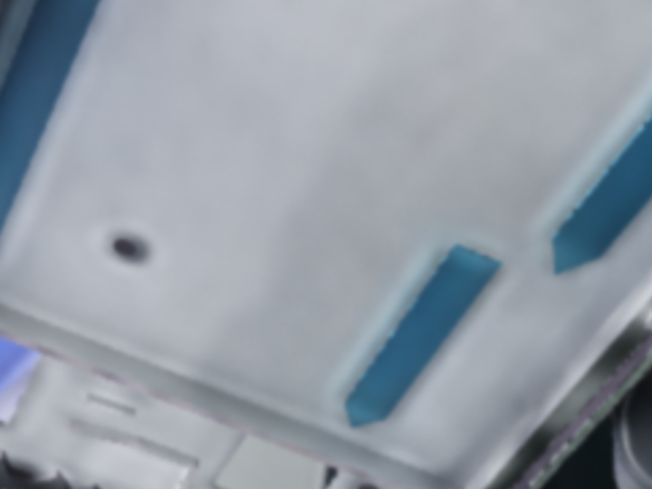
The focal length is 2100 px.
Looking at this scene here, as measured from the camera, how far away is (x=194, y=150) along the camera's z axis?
20.8 centimetres

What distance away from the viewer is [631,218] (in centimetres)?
20.3

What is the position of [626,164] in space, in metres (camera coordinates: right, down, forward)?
(0.028, -0.008, 0.197)

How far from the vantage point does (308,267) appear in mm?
218

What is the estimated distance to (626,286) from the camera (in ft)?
0.691

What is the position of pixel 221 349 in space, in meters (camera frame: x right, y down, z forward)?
(-0.012, 0.011, 0.231)

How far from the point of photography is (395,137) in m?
0.201

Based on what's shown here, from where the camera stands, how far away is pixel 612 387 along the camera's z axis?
0.708 ft

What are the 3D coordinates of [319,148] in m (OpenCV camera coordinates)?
(-0.001, -0.009, 0.204)

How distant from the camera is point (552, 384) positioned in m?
0.224

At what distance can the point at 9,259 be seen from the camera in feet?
0.742

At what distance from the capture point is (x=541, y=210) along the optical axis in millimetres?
205
